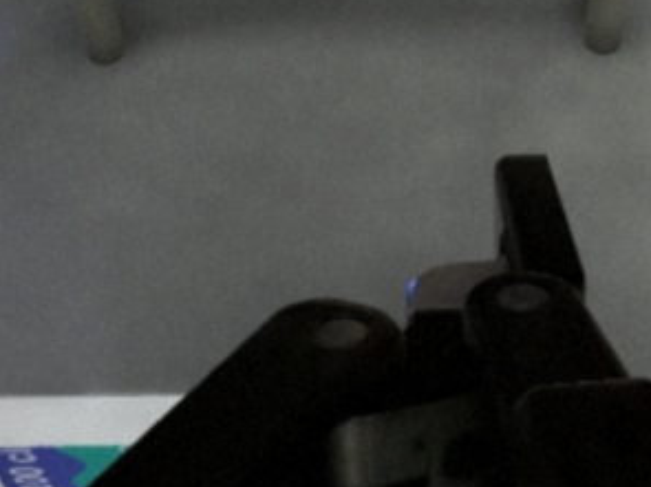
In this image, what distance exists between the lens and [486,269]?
141mm

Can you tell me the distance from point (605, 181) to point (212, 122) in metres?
0.076

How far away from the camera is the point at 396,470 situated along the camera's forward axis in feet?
0.400

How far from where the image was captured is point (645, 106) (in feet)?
0.782

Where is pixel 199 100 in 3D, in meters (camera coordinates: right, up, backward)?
(-0.025, 0.028, -0.246)

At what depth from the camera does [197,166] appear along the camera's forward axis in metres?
0.236

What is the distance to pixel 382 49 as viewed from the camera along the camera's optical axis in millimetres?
251

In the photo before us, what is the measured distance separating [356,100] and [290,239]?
0.035 m

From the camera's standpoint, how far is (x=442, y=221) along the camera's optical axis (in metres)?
0.225

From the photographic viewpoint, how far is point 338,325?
0.121m

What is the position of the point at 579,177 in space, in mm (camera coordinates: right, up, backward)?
(47, 12, -229)

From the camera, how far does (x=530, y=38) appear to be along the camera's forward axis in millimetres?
250

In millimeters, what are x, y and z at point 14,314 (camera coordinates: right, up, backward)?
(-54, -12, -219)

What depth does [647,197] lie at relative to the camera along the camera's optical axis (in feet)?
0.741
